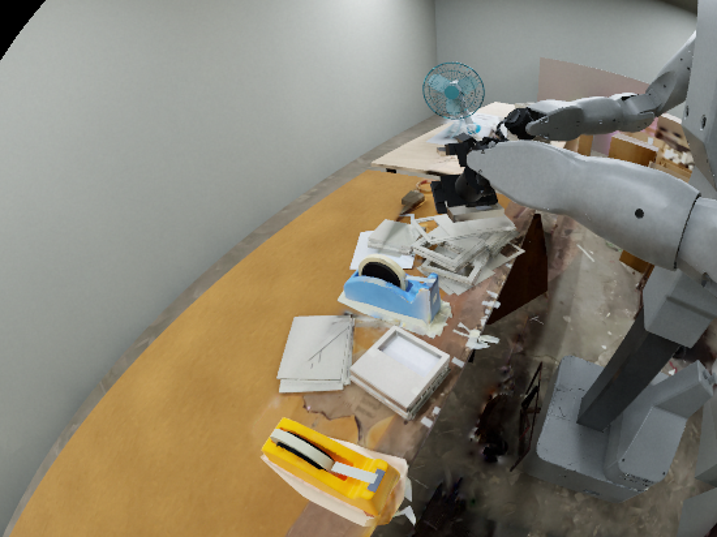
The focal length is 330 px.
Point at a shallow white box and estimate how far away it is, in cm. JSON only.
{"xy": [396, 362], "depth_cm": 52.7}
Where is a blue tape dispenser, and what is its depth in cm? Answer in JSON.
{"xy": [399, 309], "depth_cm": 63.0}
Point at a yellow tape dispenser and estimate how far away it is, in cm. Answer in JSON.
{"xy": [376, 495], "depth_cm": 33.8}
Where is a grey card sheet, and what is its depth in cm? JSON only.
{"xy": [317, 355], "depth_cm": 57.9}
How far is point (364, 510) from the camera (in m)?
0.381
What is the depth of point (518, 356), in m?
1.577
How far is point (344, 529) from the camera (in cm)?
37.8
